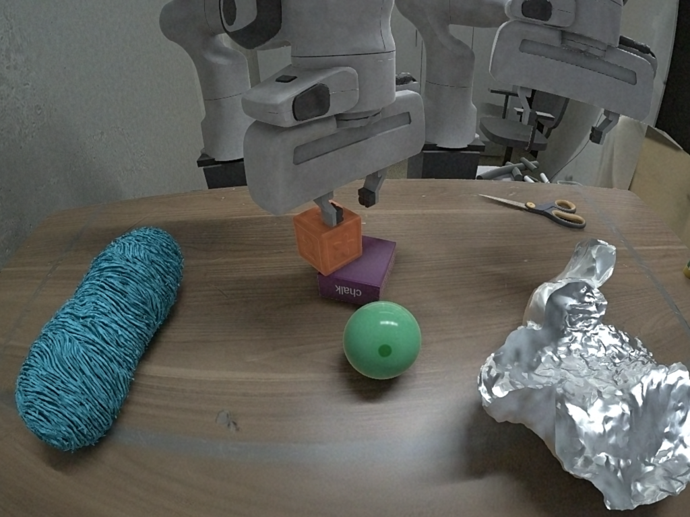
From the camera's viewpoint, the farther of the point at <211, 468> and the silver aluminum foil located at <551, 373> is the silver aluminum foil located at <551, 373>.
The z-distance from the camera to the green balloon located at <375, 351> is 10 inches.
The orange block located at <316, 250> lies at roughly 14 inches from the camera.
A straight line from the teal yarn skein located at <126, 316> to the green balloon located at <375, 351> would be 10 inches long.
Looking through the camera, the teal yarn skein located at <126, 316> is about 11 inches away.
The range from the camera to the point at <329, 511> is 8 inches.
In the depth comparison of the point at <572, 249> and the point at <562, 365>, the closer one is the point at <562, 365>.
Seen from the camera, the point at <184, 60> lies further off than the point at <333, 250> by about 37 inches.
